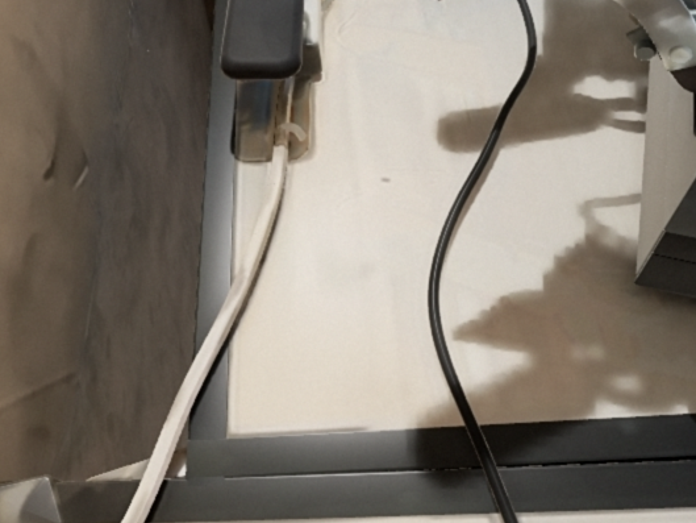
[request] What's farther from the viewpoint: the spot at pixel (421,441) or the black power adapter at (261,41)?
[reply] black power adapter at (261,41)
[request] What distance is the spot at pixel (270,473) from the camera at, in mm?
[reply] 350
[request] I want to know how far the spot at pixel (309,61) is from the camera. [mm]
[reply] 469
